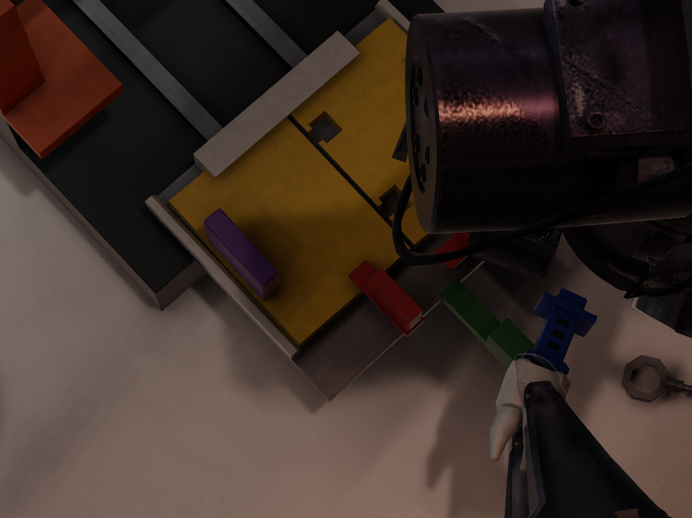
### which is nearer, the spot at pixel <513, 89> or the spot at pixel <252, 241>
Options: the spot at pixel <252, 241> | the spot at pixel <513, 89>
the spot at pixel <513, 89>

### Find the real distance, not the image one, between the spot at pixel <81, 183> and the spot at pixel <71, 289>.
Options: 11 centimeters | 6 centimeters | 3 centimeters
6 centimeters

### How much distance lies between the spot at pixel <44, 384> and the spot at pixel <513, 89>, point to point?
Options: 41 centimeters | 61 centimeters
41 centimeters

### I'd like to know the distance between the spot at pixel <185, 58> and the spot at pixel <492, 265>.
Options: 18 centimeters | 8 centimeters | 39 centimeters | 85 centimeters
18 centimeters

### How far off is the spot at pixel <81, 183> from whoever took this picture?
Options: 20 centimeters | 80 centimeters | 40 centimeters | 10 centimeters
80 centimeters

